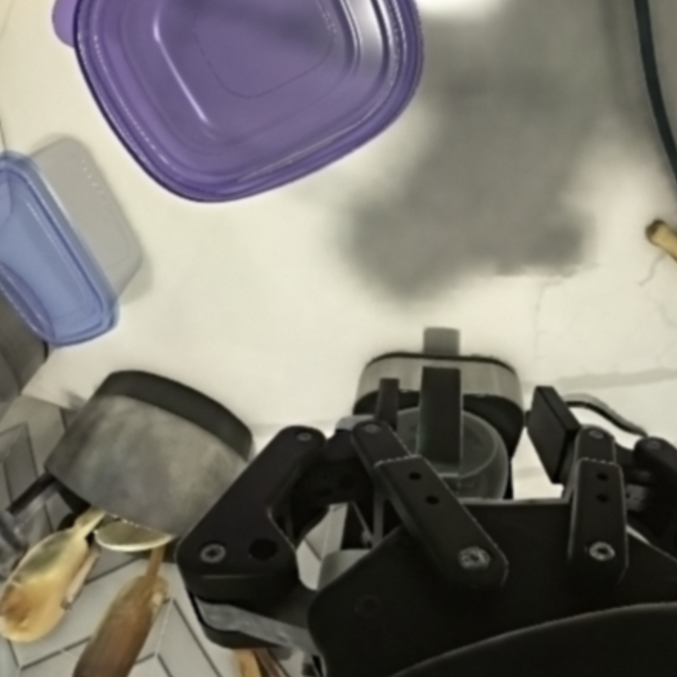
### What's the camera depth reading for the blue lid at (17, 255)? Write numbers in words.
Two hundred seventy-seven millimetres

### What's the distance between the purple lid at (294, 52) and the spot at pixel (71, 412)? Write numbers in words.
Five hundred fifty-five millimetres

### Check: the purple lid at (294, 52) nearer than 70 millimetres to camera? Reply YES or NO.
NO

